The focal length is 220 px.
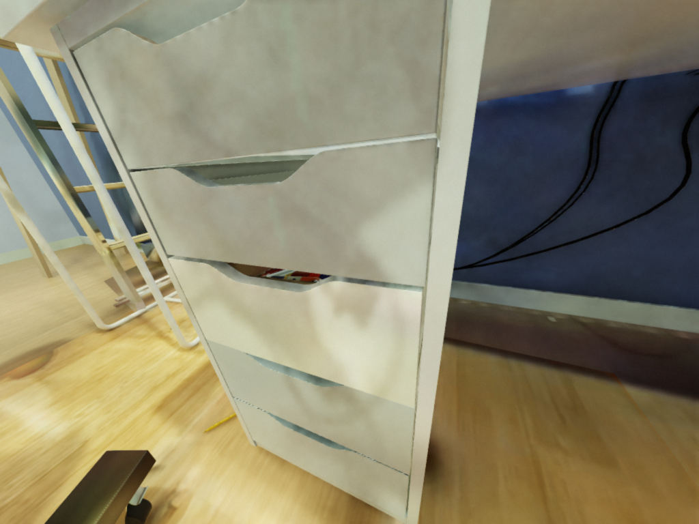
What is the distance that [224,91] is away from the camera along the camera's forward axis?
6.35 inches

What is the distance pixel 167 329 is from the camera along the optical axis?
0.888 meters

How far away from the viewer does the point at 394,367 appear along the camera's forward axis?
0.703ft

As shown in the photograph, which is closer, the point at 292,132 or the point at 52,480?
the point at 292,132

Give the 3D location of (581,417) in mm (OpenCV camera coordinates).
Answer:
(531, 358, 498)

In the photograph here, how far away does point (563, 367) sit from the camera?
614 mm

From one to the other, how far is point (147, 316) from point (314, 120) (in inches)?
49.85

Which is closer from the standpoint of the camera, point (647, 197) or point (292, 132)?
point (292, 132)

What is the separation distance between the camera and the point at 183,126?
0.190 m

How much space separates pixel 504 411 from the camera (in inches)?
20.51

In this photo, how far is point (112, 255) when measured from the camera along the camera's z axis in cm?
99.7

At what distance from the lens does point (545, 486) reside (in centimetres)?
40.2

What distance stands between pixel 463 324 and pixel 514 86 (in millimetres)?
703

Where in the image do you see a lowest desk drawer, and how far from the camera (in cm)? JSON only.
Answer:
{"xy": [370, 479], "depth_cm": 33.7}

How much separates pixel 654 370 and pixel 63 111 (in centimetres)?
158.0

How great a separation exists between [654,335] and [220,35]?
49.19 inches

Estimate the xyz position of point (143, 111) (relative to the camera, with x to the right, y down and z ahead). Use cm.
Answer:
(-19.0, -13.8, 20.0)
